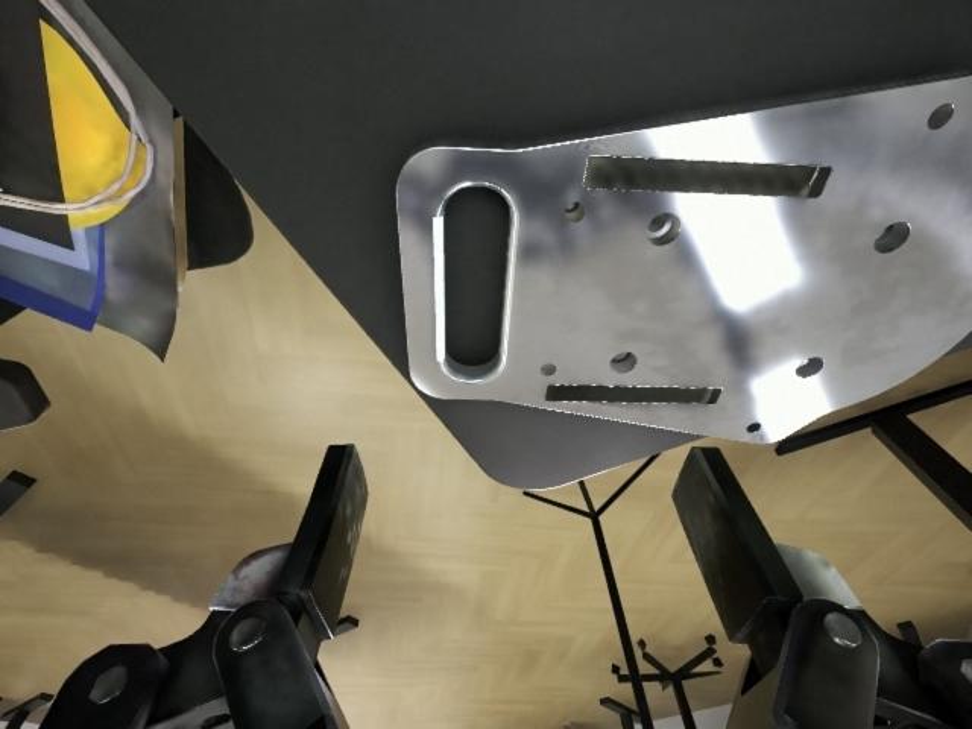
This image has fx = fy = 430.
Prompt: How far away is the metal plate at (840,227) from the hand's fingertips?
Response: 16.9 cm.

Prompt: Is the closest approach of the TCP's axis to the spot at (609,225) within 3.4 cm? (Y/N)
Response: N.

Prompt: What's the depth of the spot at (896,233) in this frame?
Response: 18.8 cm.

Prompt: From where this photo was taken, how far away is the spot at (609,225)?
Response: 17.6 cm.

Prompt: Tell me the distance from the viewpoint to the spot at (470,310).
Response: 22.2 cm.

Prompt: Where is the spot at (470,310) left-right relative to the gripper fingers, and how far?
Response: 1.9 cm to the left.

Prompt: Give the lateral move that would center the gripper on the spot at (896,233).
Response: 17.1 cm to the right.

